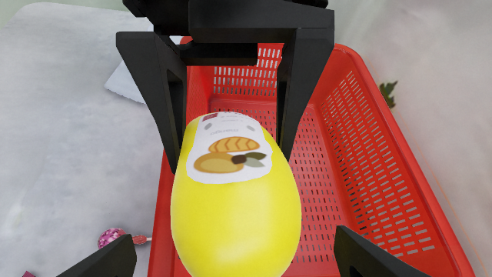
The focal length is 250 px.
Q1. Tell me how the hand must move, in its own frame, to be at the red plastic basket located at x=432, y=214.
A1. 18.5 centimetres to the right; 7.8 centimetres down; 10.8 centimetres forward

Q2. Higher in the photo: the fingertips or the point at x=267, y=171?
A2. the point at x=267, y=171

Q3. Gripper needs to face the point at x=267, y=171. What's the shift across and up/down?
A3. 1.4 centimetres to the right; 2.5 centimetres up

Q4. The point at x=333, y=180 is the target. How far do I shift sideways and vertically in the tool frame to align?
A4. 13.8 centimetres to the right; 11.4 centimetres down

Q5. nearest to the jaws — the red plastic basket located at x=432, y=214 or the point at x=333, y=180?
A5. the red plastic basket located at x=432, y=214

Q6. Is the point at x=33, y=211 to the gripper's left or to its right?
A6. left

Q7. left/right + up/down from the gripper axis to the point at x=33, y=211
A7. 23.3 centimetres to the left; 10.5 centimetres down

